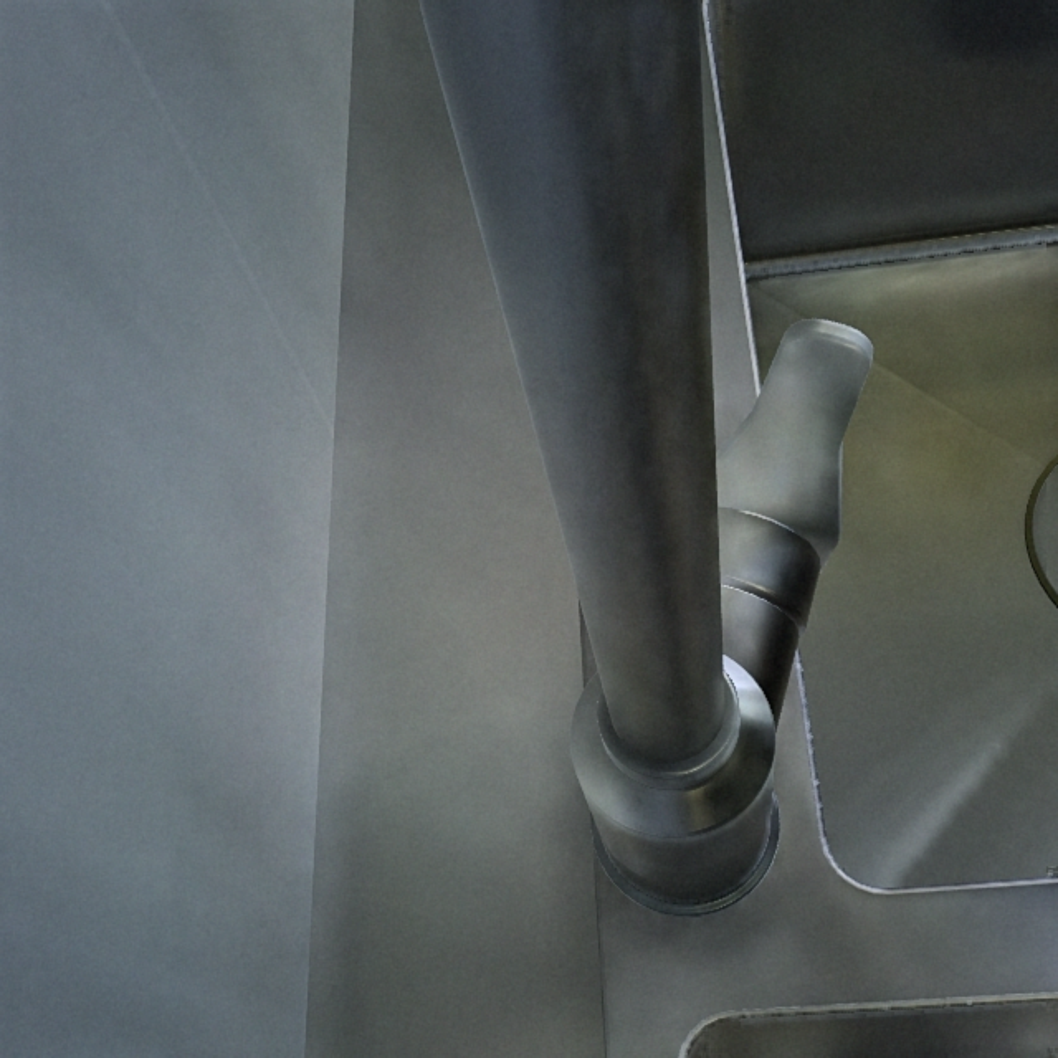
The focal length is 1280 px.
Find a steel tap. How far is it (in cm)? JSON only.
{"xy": [690, 820], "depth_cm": 26.1}
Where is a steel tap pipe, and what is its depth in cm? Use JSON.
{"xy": [556, 88], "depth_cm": 10.1}
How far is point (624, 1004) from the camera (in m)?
0.32
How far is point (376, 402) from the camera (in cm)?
41.6
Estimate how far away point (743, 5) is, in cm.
49.2
